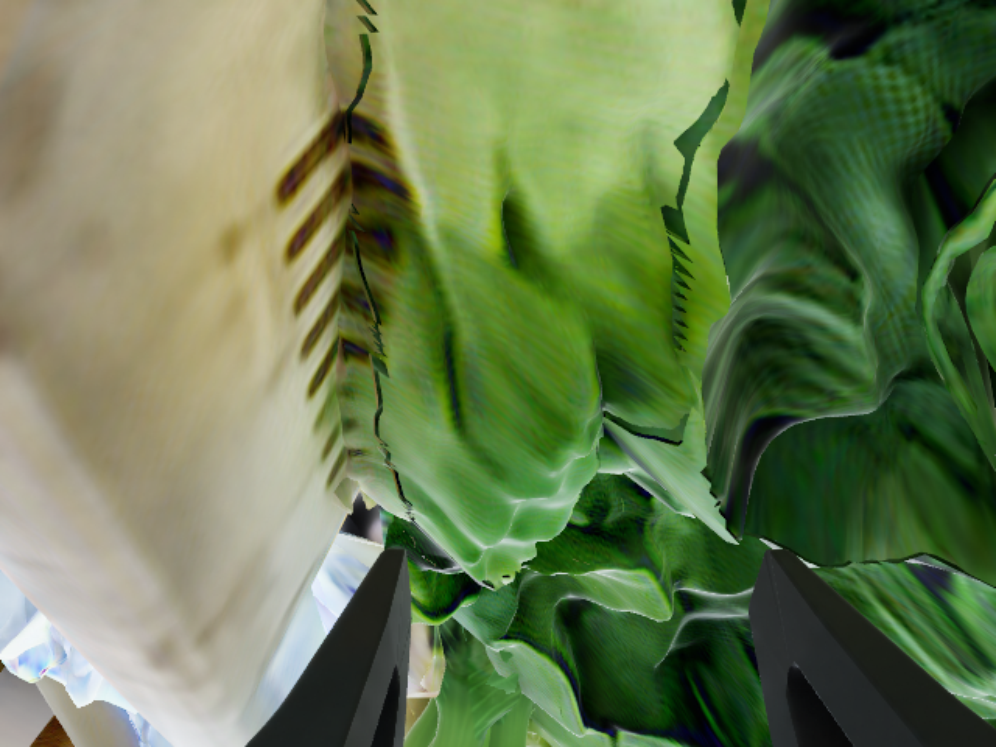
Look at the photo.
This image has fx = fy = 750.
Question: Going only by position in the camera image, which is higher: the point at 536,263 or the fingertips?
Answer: the point at 536,263

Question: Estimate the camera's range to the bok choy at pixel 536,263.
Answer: 13.2 cm

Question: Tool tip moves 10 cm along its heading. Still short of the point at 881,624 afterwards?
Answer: no

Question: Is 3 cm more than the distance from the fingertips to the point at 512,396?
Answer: no

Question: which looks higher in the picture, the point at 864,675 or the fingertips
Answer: the fingertips

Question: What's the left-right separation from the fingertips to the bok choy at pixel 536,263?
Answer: left: 0.5 cm

